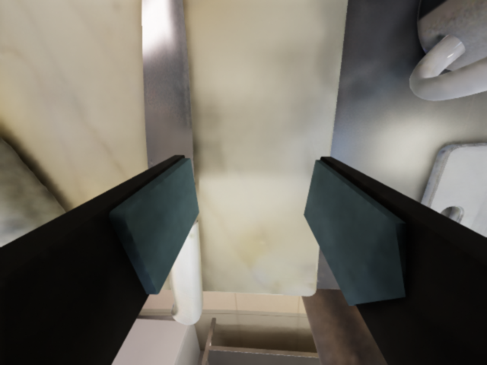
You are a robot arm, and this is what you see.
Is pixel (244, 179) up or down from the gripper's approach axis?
Move down.
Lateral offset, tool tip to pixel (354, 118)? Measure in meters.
That's 0.084 metres right.
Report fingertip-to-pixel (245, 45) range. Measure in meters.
The gap is 0.097 metres.
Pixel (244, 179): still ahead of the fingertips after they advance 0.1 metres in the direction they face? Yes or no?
no
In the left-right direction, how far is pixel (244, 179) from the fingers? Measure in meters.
0.005 metres left, approximately.
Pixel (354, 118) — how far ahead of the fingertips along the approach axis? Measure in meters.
About 0.076 metres.
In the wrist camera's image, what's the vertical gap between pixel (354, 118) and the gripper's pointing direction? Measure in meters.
Around 0.026 metres up, I think.
